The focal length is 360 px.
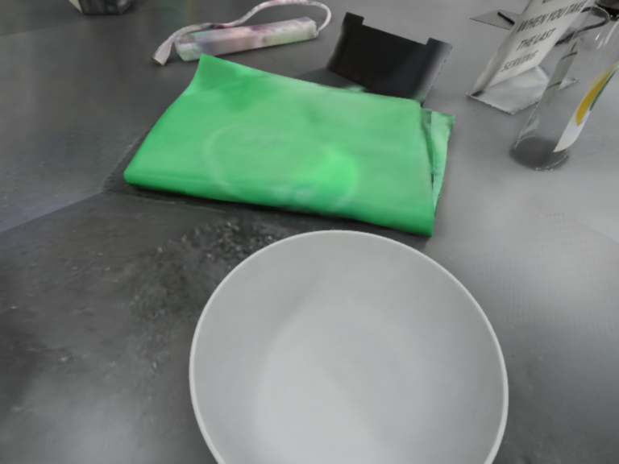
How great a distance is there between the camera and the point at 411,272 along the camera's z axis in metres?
0.258

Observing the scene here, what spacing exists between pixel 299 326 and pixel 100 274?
0.600ft

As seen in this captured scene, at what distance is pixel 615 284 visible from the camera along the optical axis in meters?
0.316

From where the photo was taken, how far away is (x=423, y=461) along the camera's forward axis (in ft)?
0.667

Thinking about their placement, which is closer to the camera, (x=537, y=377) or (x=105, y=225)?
(x=537, y=377)

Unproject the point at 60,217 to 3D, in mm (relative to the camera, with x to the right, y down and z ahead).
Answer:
(-250, -15, 362)

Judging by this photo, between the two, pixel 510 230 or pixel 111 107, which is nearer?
pixel 510 230

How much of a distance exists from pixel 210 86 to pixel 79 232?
24.9 cm

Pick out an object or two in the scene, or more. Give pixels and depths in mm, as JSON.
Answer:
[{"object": "white paper sign", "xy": [497, 81], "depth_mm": 587}, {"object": "clear plastic bottle", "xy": [560, 93], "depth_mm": 375}, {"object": "power strip", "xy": [227, 35], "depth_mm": 645}, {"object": "green folded cloth", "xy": [220, 132], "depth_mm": 417}]

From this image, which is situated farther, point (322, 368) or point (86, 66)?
point (86, 66)

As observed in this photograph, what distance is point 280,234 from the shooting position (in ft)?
1.153

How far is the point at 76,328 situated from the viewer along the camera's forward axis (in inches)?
10.96

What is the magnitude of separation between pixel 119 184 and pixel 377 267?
0.302 metres

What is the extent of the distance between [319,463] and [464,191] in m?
0.311

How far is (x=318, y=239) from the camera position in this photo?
26.3cm

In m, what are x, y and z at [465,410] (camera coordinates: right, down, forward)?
(0.090, 0.103, 0.209)

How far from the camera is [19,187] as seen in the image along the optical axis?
1.290 feet

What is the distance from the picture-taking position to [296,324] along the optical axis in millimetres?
272
